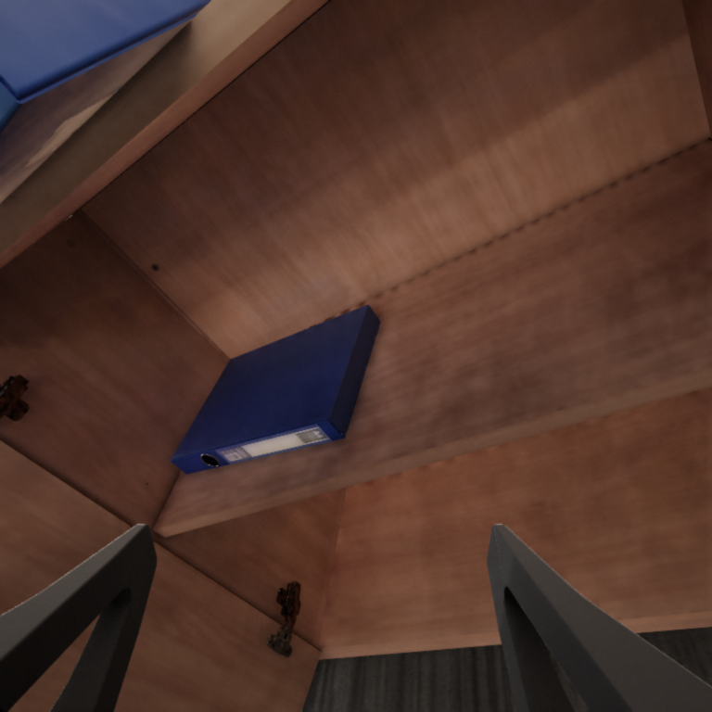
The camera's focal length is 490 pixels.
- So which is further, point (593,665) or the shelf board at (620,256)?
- The shelf board at (620,256) is further.
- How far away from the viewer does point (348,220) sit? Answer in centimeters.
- Estimated at 78.0 centimeters.
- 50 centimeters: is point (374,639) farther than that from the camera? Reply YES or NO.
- YES.
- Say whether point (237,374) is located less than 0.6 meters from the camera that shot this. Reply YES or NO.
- NO.
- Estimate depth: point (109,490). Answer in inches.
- Estimated at 27.7 inches.
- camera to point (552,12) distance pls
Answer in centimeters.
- About 57.5 centimeters.
